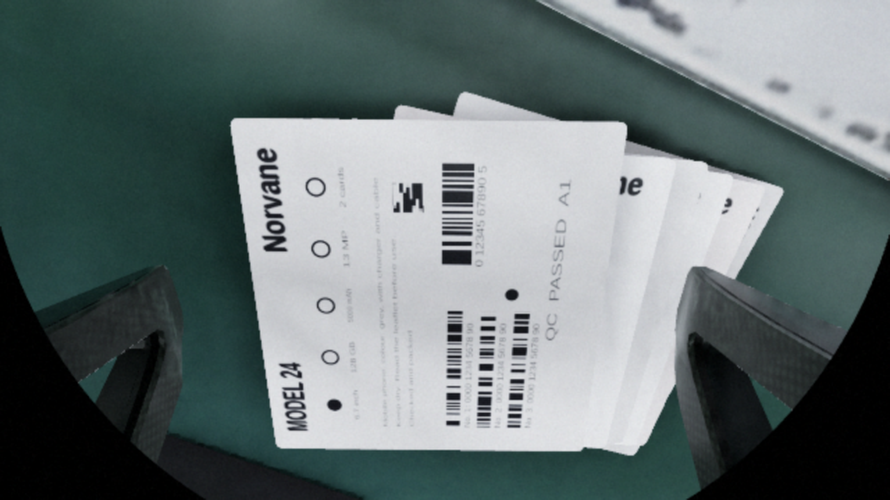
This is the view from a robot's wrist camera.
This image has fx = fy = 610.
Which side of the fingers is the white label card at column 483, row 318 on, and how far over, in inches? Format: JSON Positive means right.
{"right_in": 0.5}
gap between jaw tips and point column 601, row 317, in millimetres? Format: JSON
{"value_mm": 43}
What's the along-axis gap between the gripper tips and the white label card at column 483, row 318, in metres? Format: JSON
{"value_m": 0.012}
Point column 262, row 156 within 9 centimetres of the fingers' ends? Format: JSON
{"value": true}
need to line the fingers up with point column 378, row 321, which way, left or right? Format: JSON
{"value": "left"}
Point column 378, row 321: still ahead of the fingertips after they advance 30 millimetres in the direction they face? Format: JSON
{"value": false}
